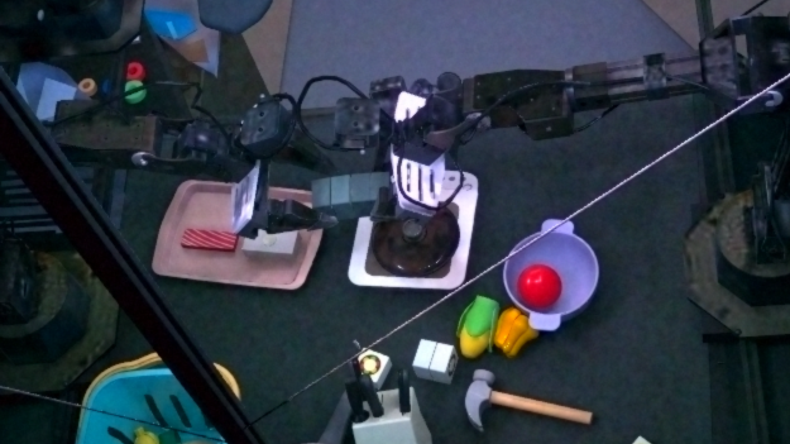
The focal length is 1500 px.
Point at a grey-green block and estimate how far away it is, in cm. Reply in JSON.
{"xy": [344, 187], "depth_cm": 169.3}
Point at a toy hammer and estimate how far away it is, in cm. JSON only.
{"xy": [478, 391], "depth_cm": 182.9}
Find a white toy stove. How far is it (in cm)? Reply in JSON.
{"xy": [450, 276], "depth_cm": 191.1}
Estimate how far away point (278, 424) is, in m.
1.874
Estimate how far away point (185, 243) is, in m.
2.020
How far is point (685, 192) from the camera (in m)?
1.966
